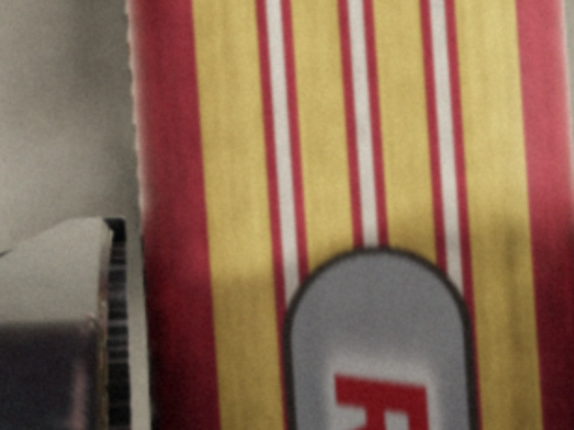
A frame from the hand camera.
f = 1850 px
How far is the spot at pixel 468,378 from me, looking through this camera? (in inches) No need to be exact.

The spot at pixel 468,378 has a depth from the camera of 4 in.

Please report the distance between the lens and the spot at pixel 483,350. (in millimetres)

The spot at pixel 483,350 lies at roughly 94 mm from the camera.

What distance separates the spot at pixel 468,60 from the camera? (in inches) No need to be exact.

From where the picture was taken, the spot at pixel 468,60 is about 4 in away.

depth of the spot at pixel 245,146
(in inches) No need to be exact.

Relative to the camera, the spot at pixel 245,146 sits at a depth of 4 in.

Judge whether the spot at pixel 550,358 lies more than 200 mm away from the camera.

No.

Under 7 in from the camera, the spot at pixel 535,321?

Yes.

